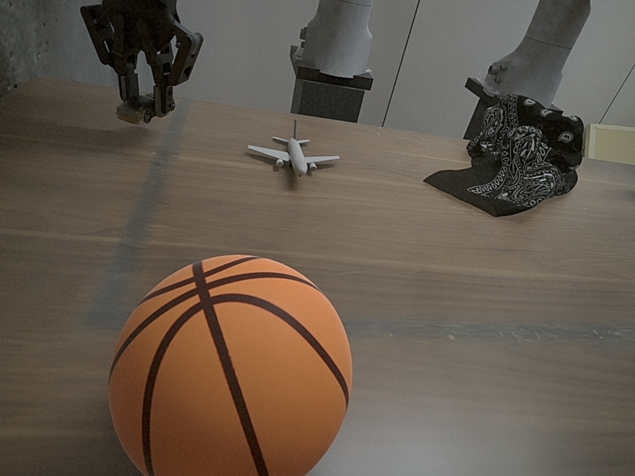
| lens-to-black bandana at (x=510, y=183) distance | 59.0 centimetres |
| the toy airplane at (x=294, y=145) depth estimate | 54.7 centimetres |
| Euclidean distance the orange ball at (x=254, y=348) to the black bandana at (x=510, y=183) | 53.9 centimetres |
| the orange ball at (x=254, y=348) z distance from camera | 15.9 centimetres |
| lens-to-toy car at (x=137, y=113) distance | 46.7 centimetres |
